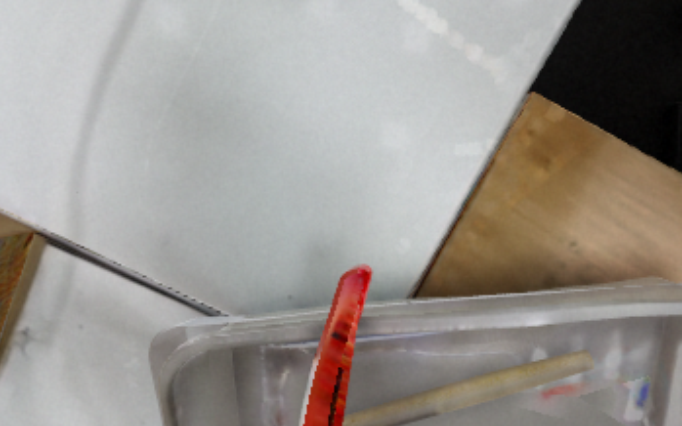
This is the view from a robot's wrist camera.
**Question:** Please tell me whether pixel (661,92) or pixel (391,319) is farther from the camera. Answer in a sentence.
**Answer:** Pixel (661,92) is more distant.

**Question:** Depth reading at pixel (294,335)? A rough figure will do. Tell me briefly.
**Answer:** Approximately 6in.

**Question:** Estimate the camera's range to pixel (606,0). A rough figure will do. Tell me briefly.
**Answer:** Roughly 26in.

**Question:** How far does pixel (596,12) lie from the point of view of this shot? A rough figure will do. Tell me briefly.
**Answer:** About 26in.

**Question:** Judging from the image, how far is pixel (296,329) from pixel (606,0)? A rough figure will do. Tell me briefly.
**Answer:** Around 28in.

